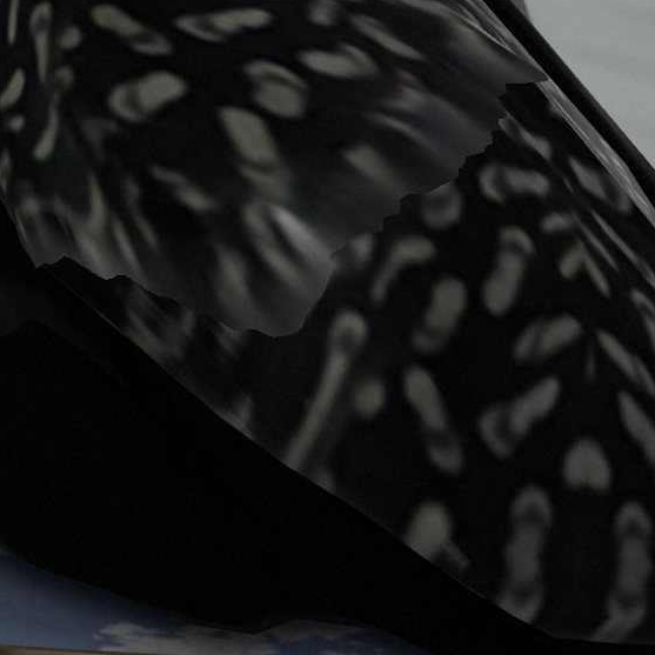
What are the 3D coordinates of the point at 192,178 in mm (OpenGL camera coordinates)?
(-33, 36, -279)

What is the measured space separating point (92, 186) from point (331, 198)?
0.060 metres

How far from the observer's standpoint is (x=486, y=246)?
0.288m

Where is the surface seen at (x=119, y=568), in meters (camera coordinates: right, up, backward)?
(-0.056, -0.064, -0.313)

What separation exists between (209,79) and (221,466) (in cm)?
10.4

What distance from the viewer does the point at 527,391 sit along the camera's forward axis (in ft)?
0.943

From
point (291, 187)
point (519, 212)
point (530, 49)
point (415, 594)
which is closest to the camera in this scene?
point (291, 187)

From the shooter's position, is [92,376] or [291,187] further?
[92,376]

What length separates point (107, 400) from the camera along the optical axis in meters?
0.302

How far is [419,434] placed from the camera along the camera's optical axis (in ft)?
0.906

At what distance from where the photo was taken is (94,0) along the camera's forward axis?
308mm

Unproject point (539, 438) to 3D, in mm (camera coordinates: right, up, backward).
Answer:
(51, -26, -287)

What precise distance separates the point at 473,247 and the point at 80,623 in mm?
148

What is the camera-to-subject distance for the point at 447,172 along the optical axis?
0.288 meters

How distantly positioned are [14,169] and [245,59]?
0.217 ft

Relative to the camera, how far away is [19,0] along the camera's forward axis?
316mm

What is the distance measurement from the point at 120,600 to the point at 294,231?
0.408 ft

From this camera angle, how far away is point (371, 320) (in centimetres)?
27.5

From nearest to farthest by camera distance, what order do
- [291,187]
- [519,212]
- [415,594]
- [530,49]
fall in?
[291,187] < [519,212] < [415,594] < [530,49]

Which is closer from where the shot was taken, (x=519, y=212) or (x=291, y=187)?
(x=291, y=187)

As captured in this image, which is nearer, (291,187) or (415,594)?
(291,187)

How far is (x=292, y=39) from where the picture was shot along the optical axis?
30.3 centimetres

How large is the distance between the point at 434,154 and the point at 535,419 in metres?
0.069
